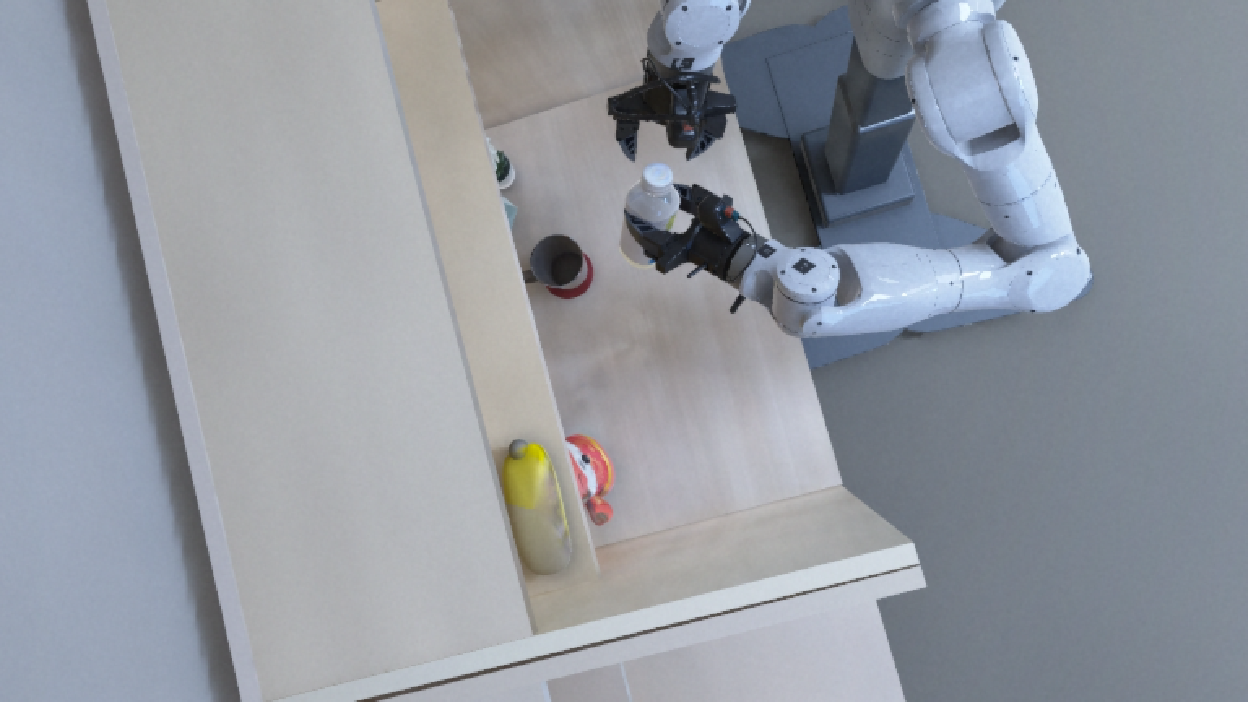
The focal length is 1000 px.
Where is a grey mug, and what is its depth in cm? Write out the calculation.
Position in the image: (554, 265)
Edges: (530, 257), (586, 264)
Size in the image = sqrt((586 - 530)^2 + (264 - 257)^2) = 56 px
Real size: about 9.6 cm
Depth = focal length * real size / size in the image = 1000 * 9.6 / 56 = 171.4 cm
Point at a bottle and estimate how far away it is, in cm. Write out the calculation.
Position in the image: (665, 203)
Edges: (625, 196), (677, 211)
Size in the image = sqrt((677 - 625)^2 + (211 - 196)^2) = 54 px
Real size: about 7.1 cm
Depth = focal length * real size / size in the image = 1000 * 7.1 / 54 = 131.5 cm
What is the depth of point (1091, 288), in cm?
225.2
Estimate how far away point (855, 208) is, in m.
2.26
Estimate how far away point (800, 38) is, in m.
2.39
